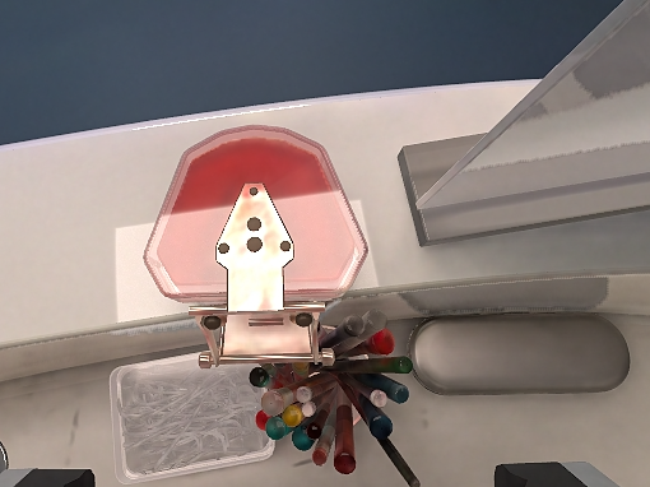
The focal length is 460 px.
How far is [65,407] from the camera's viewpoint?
1.250ft

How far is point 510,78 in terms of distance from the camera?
136.5cm

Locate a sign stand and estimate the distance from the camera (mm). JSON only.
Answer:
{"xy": [583, 147], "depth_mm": 166}

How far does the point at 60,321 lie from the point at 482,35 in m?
1.476

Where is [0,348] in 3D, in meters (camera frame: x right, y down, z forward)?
(-0.153, 0.050, 0.208)

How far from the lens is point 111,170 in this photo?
0.228 m

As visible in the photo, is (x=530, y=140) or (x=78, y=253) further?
(x=78, y=253)

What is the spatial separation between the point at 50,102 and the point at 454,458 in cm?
136.3

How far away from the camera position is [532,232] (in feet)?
0.776

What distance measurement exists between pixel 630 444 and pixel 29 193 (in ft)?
1.540

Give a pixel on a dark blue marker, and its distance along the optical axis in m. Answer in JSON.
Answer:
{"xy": [376, 423], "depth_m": 0.264}

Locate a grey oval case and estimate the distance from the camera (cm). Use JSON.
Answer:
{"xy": [538, 356], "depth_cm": 39.8}

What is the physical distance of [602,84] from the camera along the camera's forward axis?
113 millimetres

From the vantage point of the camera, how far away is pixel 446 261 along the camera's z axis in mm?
230

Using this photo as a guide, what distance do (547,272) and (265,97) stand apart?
1.181 m

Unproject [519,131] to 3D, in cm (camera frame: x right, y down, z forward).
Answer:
(5.4, -3.2, 13.6)

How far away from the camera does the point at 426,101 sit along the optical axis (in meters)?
0.249

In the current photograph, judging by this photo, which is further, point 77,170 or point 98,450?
point 98,450

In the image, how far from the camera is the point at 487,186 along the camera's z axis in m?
0.199

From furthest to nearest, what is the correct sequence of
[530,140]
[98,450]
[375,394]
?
1. [98,450]
2. [375,394]
3. [530,140]
